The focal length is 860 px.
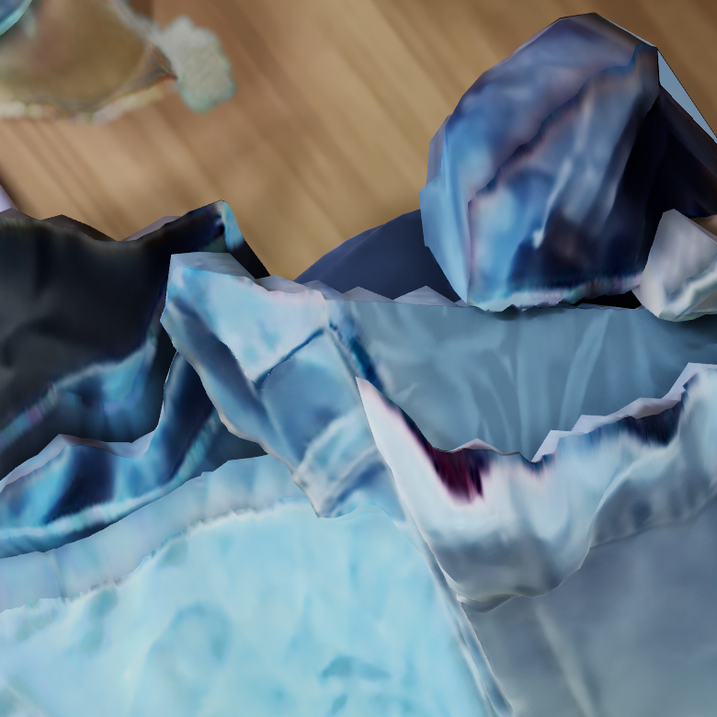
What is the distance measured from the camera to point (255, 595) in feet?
0.84

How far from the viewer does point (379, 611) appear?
0.23 metres

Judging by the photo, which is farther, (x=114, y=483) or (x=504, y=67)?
(x=114, y=483)

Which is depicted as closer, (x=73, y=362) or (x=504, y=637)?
(x=504, y=637)

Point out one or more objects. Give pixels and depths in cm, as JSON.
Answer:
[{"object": "light blue jeans", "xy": [653, 445], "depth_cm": 17.1}, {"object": "blue garment", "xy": [559, 150], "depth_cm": 20.0}]

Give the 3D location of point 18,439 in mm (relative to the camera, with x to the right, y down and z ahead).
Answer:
(-117, 29, 311)

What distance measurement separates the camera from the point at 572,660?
0.646 feet

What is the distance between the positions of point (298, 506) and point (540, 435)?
7.3 centimetres

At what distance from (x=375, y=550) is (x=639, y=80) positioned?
0.13 meters

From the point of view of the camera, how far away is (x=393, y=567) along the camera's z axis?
8.96 inches

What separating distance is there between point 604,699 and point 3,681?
0.599 ft

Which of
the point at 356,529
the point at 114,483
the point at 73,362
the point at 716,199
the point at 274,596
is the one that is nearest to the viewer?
the point at 716,199

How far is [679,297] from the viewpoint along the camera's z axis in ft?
0.62

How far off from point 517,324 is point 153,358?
0.15m

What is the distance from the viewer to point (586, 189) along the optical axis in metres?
0.20

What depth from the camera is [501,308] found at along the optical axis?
7.91 inches

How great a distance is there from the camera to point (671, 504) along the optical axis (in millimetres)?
177

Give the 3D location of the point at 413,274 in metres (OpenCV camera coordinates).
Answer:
(0.017, -0.026, 0.270)
